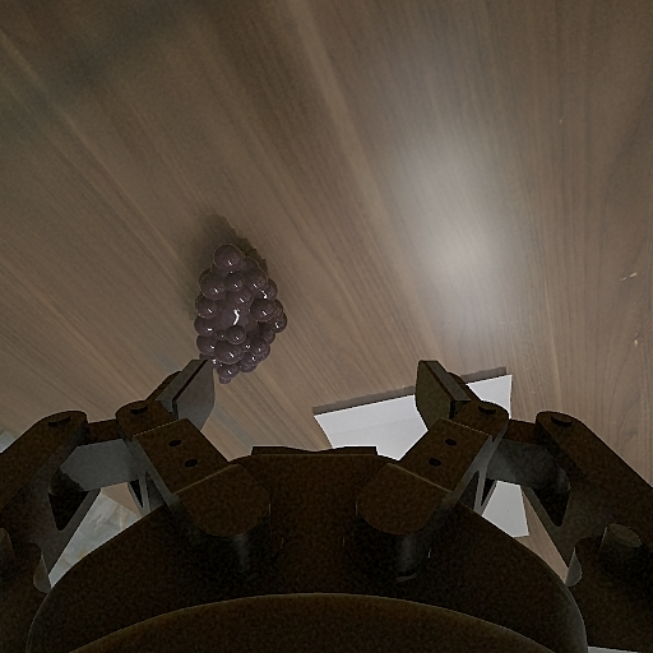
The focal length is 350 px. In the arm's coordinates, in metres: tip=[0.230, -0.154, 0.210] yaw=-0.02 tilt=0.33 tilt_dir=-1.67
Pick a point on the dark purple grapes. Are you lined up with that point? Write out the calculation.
Dark purple grapes: at (223, 336)
Spot straight below the gripper: (323, 233)
Offset right in the picture ~ -0.078 m
Offset up in the picture ~ -0.068 m
Picture right, in the arm's axes = (cos(yaw), sin(yaw)) = (cos(-0.02), sin(-0.02)) = (1.000, -0.020)
Picture up, in the arm's axes = (-sin(yaw), cos(yaw)) = (0.020, 1.000)
Move = offset right * picture right + offset up * picture up = -0.078 * (1.000, -0.020) + (-0.068) * (0.020, 1.000) = (-0.079, -0.066) m
Goal = tip + move = (0.230, -0.154) + (-0.079, -0.066) = (0.151, -0.220) m
Length of the move = sqrt((-0.079)**2 + (-0.066)**2) = 0.103 m
Lined up (within 0.02 m)? 0.103 >= 0.02, so no
